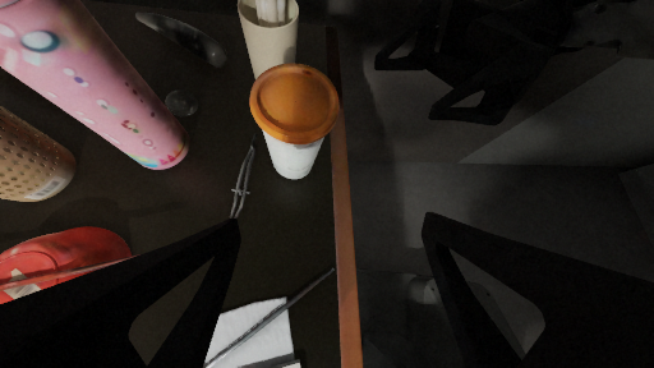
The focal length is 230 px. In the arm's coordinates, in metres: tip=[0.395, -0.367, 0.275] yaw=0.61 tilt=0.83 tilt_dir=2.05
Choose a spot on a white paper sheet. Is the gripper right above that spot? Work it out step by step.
White paper sheet: at (276, 345)
Going straight down, the gripper lands at: (307, 249)
Offset right in the picture: about -0.031 m
Offset up in the picture: about -0.098 m
Picture right, in the arm's axes = (cos(yaw), sin(yaw)) = (cos(0.61), sin(0.61)) = (0.820, 0.573)
Picture up, in the arm's axes = (-sin(yaw), cos(yaw)) = (-0.573, 0.820)
Move = offset right * picture right + offset up * picture up = -0.031 * (0.820, 0.573) + (-0.098) * (-0.573, 0.820) = (0.031, -0.098) m
Target = tip + move = (0.395, -0.367) + (0.031, -0.098) = (0.426, -0.465) m
Distance to move = sqrt(0.031^2 + (-0.098)^2) = 0.103 m
Lined up (within 0.02 m)? 0.103 >= 0.02, so no
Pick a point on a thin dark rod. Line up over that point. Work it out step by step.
Thin dark rod: at (231, 348)
Going straight down, the gripper lands at: (307, 249)
Offset right in the picture: about -0.075 m
Offset up in the picture: about -0.097 m
Picture right, in the arm's axes = (cos(yaw), sin(yaw)) = (cos(0.61), sin(0.61)) = (0.820, 0.573)
Picture up, in the arm's axes = (-sin(yaw), cos(yaw)) = (-0.573, 0.820)
Move = offset right * picture right + offset up * picture up = -0.075 * (0.820, 0.573) + (-0.097) * (-0.573, 0.820) = (-0.006, -0.123) m
Target = tip + move = (0.395, -0.367) + (-0.006, -0.123) = (0.389, -0.490) m
Distance to move = sqrt((-0.006)^2 + (-0.123)^2) = 0.123 m
Lined up before moving (within 0.02 m)? 0.123 >= 0.02, so no
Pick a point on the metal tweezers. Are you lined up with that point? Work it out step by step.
Metal tweezers: at (244, 165)
Going straight down, the gripper lands at: (307, 249)
Offset right in the picture: about -0.085 m
Offset up in the picture: about 0.105 m
Picture right, in the arm's axes = (cos(yaw), sin(yaw)) = (cos(0.61), sin(0.61)) = (0.820, 0.573)
Picture up, in the arm's axes = (-sin(yaw), cos(yaw)) = (-0.573, 0.820)
Move = offset right * picture right + offset up * picture up = -0.085 * (0.820, 0.573) + 0.105 * (-0.573, 0.820) = (-0.130, 0.037) m
Target = tip + move = (0.395, -0.367) + (-0.130, 0.037) = (0.265, -0.330) m
Distance to move = sqrt((-0.130)^2 + 0.037^2) = 0.135 m
Lined up (within 0.02 m)? 0.135 >= 0.02, so no
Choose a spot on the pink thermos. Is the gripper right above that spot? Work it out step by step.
Pink thermos: at (44, 50)
Going straight down, the gripper lands at: (307, 249)
Offset right in the picture: about -0.171 m
Offset up in the picture: about 0.103 m
Picture right, in the arm's axes = (cos(yaw), sin(yaw)) = (cos(0.61), sin(0.61)) = (0.820, 0.573)
Picture up, in the arm's axes = (-sin(yaw), cos(yaw)) = (-0.573, 0.820)
Move = offset right * picture right + offset up * picture up = -0.171 * (0.820, 0.573) + 0.103 * (-0.573, 0.820) = (-0.199, -0.014) m
Target = tip + move = (0.395, -0.367) + (-0.199, -0.014) = (0.196, -0.381) m
Distance to move = sqrt((-0.199)^2 + (-0.014)^2) = 0.199 m
Lined up (within 0.02 m)? 0.199 >= 0.02, so no
